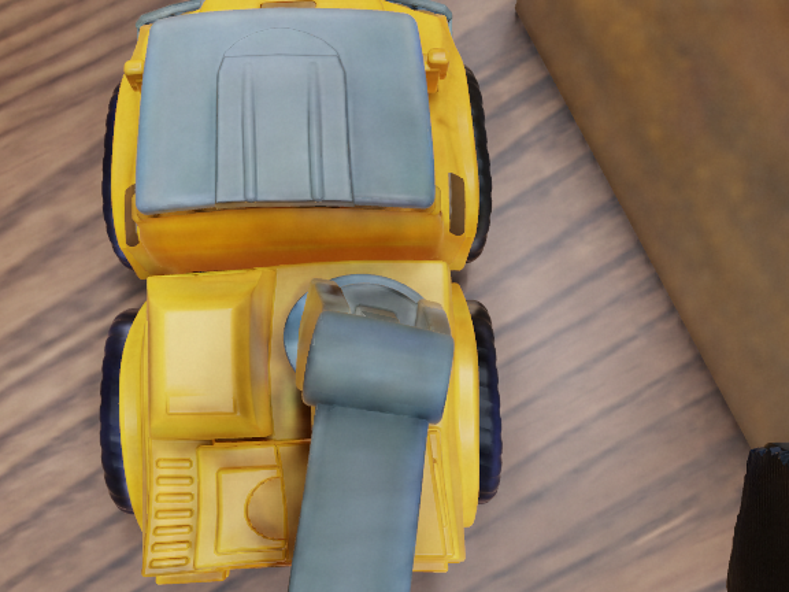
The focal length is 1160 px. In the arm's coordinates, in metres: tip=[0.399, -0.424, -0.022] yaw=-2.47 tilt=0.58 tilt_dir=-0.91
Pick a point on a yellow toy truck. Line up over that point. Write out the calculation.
Yellow toy truck: at (365, 418)
Going straight down, the gripper lands at: (333, 515)
Error right in the picture ~ 0.004 m
Error up in the picture ~ 0.011 m
Picture right, in the arm's axes = (cos(yaw), sin(yaw)) = (cos(-2.47), sin(-2.47)) = (-0.783, -0.622)
Picture up, in the arm's axes = (-sin(yaw), cos(yaw)) = (0.622, -0.783)
Move = error right * picture right + error up * picture up = 0.004 * (-0.783, -0.622) + 0.011 * (0.622, -0.783) = (0.004, -0.011) m
Goal = tip + move = (0.399, -0.424) + (0.004, -0.011) = (0.403, -0.435) m
Length of the move = sqrt(0.004**2 + (-0.011)**2) = 0.012 m
Lined up to begin with (within 0.02 m)? 0.012 < 0.02, so yes
